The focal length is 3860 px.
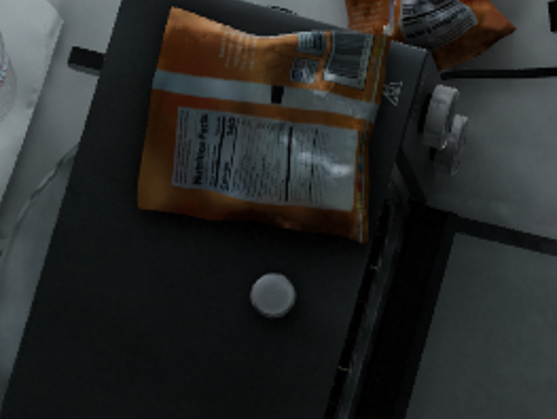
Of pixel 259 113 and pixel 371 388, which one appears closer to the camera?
pixel 259 113

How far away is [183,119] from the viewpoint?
2476mm

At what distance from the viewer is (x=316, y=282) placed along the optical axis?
247.7cm

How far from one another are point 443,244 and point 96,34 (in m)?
0.288

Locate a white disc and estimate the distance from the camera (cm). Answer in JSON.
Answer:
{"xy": [274, 301], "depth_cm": 246.8}

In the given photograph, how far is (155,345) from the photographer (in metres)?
2.471

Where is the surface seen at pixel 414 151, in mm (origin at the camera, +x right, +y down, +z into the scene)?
(90, -38, 2551)

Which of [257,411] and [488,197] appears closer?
[257,411]

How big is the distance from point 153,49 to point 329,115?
0.126 m

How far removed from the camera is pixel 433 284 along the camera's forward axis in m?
2.652

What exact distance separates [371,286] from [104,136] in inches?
8.93

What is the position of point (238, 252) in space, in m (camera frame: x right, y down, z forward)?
(-0.026, 0.028, 2.480)

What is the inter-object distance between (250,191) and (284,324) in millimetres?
89

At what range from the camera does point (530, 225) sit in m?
2.692

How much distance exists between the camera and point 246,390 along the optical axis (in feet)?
8.091

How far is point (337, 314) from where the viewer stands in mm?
2474

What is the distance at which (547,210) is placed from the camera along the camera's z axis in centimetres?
269.3
